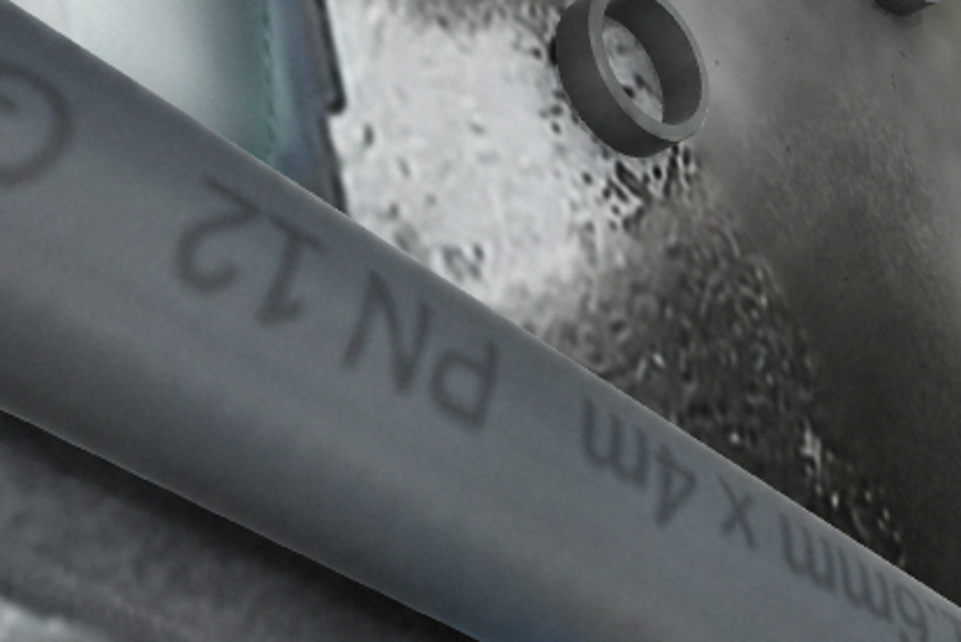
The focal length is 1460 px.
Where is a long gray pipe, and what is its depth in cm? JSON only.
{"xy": [800, 638], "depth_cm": 13.6}
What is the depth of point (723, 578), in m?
0.13
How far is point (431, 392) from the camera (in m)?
0.11
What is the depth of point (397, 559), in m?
0.12
